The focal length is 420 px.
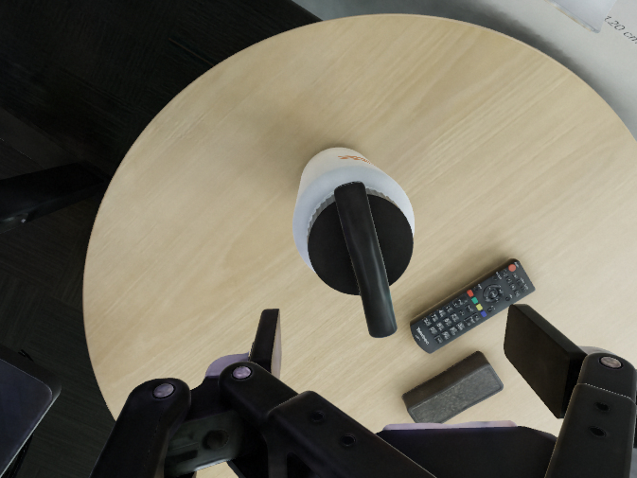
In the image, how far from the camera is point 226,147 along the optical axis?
476mm

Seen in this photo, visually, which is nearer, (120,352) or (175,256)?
(175,256)

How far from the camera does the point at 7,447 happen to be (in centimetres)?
45.2

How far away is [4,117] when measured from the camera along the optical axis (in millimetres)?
1002

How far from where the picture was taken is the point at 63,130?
1108 mm

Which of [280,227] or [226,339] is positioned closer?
[280,227]

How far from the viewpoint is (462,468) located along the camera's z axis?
0.082 m

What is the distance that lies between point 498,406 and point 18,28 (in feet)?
4.379

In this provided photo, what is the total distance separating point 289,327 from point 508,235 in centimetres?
30.1

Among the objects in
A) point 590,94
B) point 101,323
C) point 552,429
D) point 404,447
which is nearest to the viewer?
point 404,447

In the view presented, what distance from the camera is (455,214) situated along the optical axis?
0.503 m

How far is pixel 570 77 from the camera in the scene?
0.459m

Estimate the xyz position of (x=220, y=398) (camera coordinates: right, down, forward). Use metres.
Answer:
(-0.025, 0.041, 0.108)

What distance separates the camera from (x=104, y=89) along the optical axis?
1.080 meters

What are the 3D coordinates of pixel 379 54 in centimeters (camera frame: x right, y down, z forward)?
(6.7, -20.4, 45.0)

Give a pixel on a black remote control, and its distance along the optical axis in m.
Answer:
(448, 327), 0.518 m

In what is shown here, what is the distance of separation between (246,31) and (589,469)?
114.6cm

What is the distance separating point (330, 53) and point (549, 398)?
412mm
